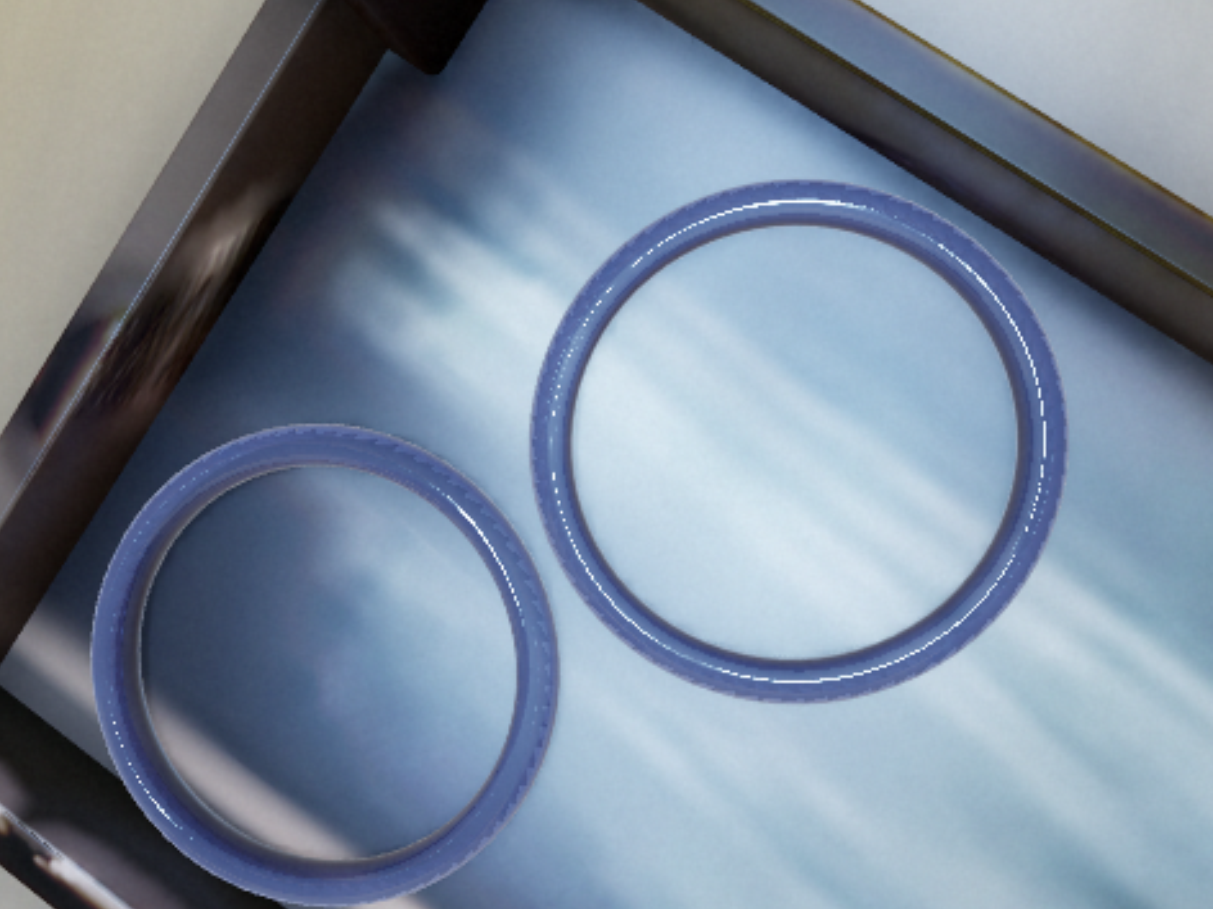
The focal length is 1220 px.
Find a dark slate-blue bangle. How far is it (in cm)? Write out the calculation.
Pixel: (1042, 478)
Endpoints: (530, 442), (1069, 442)
Apparent span = 1069 - 530 = 539 px
Physical span ≈ 6.8 cm
Depth = focal length * physical span / apparent span = 1220 * 6.8 / 539 = 15.4 cm
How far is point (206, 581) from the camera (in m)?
0.183
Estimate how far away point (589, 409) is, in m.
0.171
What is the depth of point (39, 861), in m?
0.162
